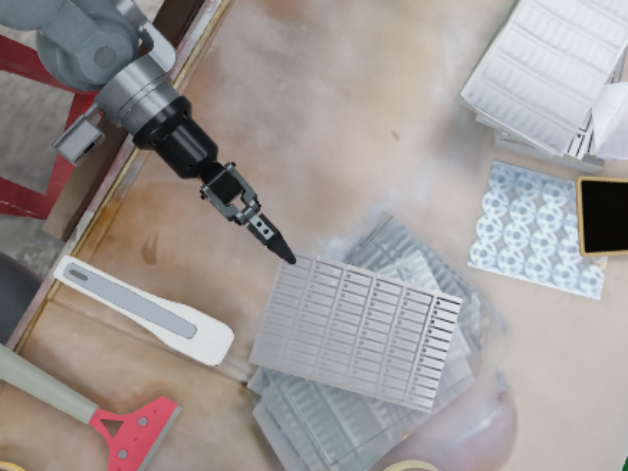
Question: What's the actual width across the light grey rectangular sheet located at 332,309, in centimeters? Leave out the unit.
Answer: 12.0

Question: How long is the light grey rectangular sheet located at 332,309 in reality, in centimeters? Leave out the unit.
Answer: 19.2

